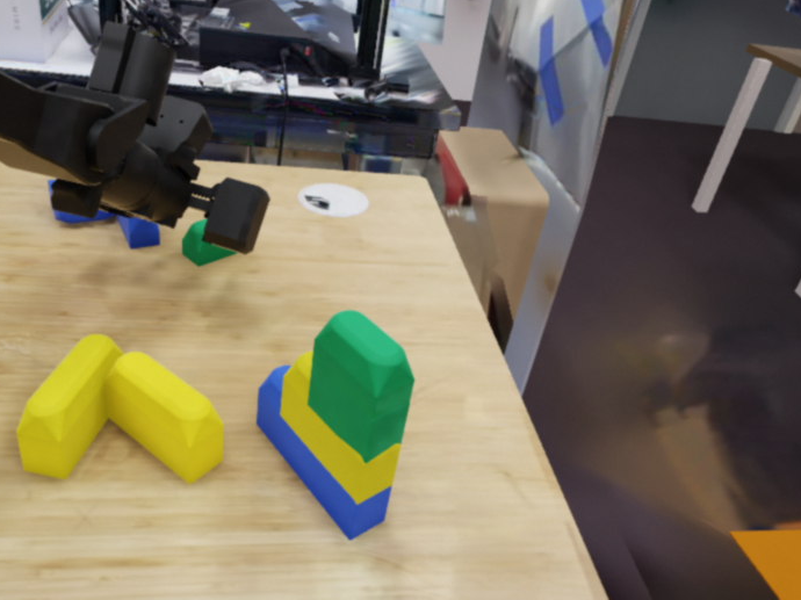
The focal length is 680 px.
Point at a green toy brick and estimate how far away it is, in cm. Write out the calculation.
Location: (343, 352)
Edge pixels: (326, 323), (406, 403)
Apparent span = √((406 − 326)² + (403 − 323)²) = 113 px
Actual span ≈ 7.0 cm
Distance from the camera = focal length × actual span ÷ apparent span = 680 × 7.0 ÷ 113 = 42.1 cm
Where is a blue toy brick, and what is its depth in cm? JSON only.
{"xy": [347, 517], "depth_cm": 46.4}
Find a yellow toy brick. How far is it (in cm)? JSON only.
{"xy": [359, 484], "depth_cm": 44.2}
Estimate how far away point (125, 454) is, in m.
0.507
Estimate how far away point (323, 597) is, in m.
0.433
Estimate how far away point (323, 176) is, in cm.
96.3
